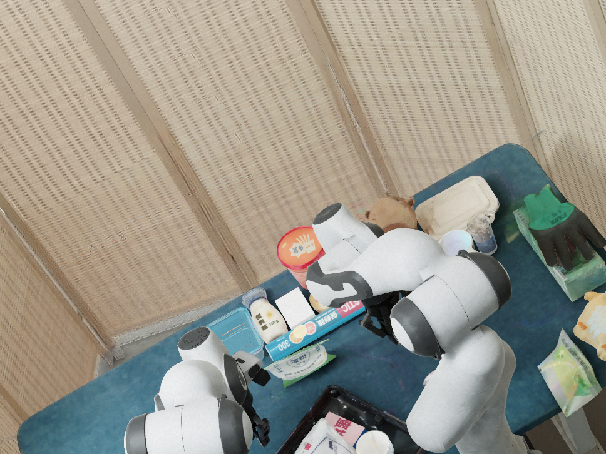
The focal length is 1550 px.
Relative to the camera, the point at (482, 198) sits at a depth of 3.5 m.
The Euclidean distance from the point at (419, 294) to the point at (482, 198) measures 1.0 m.
The point at (243, 249) is more remote from the camera than the point at (503, 320) by 1.1 m.
Straight-line distance, the point at (243, 249) to the point at (8, 436): 0.9 m.
Measured from the camera, the point at (8, 436) is 3.9 m away.
Looking through the camera, the point at (419, 294) is about 2.6 m away.
